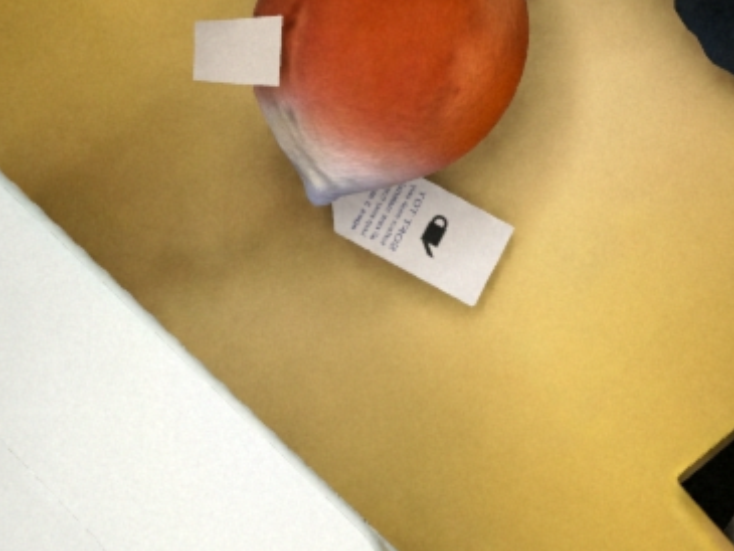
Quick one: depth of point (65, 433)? 283 mm
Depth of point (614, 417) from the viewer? 438 mm
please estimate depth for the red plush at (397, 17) 396 mm
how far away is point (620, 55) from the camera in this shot 470 mm
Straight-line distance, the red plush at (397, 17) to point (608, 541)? 147 mm
